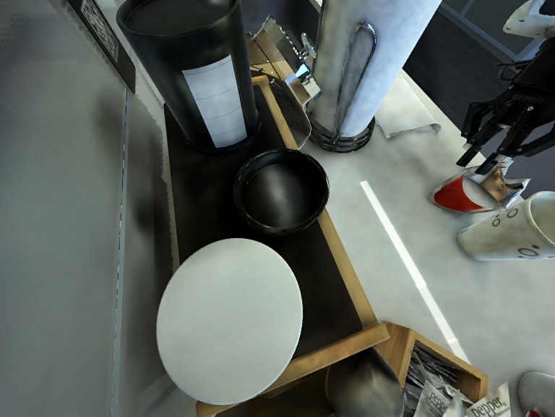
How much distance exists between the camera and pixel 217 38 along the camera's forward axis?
0.313 feet

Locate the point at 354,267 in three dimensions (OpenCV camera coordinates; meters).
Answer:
(0.132, 0.101, 0.311)

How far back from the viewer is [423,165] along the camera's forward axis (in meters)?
0.398

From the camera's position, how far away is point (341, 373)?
0.110m

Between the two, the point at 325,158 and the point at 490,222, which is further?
the point at 325,158

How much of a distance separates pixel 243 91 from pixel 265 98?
0.075m

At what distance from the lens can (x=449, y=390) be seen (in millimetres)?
198

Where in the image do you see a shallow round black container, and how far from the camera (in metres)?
[284,209], 0.138 metres

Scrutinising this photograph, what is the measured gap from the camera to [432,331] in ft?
0.903

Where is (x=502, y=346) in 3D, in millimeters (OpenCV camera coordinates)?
(333, 204, 268)

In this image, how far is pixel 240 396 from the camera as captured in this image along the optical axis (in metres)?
0.071

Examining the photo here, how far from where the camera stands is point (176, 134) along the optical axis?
170 mm

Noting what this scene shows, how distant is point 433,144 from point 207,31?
1.711ft

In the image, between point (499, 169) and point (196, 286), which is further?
point (499, 169)

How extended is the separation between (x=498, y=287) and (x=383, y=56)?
407mm

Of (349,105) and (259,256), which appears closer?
(259,256)

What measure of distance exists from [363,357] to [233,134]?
0.577 ft

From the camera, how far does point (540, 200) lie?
9.96 inches
